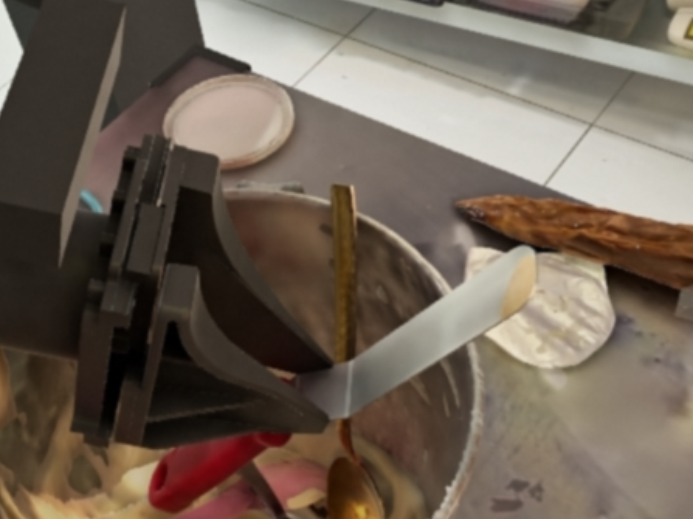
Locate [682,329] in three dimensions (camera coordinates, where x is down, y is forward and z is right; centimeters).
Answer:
(4.4, 62.3, 21.0)

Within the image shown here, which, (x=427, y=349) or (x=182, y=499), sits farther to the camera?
(x=182, y=499)

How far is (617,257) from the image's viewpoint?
25.23 inches

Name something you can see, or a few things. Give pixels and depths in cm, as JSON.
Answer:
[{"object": "red handled offset spatula", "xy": [473, 307], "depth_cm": 35.3}, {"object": "round lid", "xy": [250, 124], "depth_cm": 77.2}]

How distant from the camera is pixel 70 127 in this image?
274 mm

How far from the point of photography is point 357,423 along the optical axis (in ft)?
1.735

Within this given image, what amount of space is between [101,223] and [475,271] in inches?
14.14

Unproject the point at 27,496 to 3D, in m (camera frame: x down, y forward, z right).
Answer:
(0.112, 0.443, -0.150)

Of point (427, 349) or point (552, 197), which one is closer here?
point (427, 349)

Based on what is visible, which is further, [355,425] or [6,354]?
[355,425]

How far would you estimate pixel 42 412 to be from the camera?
466mm

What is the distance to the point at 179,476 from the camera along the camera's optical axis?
1.519 ft

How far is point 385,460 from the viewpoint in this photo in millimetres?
513

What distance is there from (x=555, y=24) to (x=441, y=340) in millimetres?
1548

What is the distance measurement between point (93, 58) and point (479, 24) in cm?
165.7

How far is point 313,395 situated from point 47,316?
12.5cm

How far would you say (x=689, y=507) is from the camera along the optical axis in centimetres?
54.6

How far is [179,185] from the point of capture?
13.13 inches
